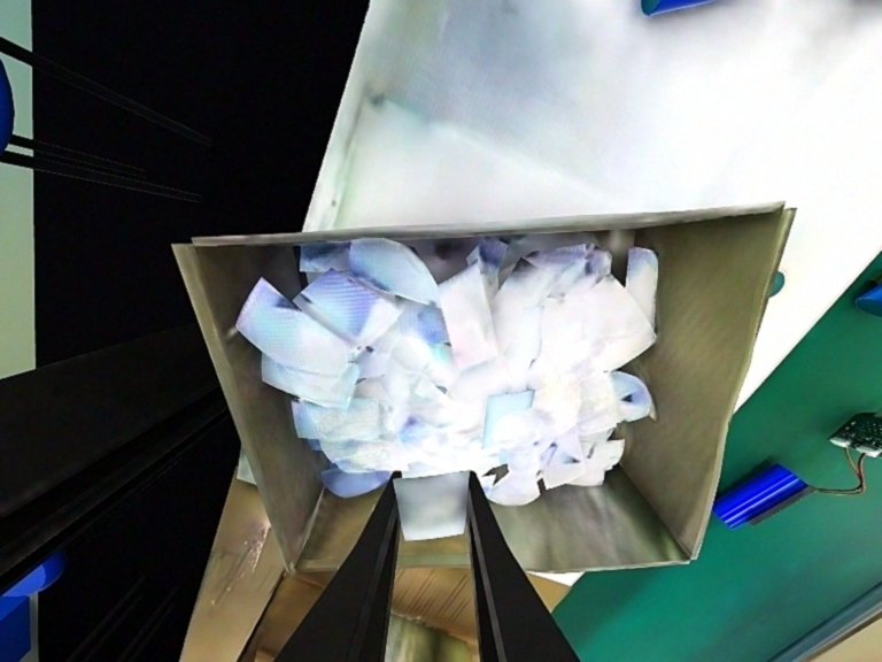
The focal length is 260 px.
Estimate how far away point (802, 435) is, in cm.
22.0
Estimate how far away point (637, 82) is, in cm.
13.6
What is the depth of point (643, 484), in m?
0.169
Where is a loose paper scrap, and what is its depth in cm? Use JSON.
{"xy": [564, 314], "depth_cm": 13.3}
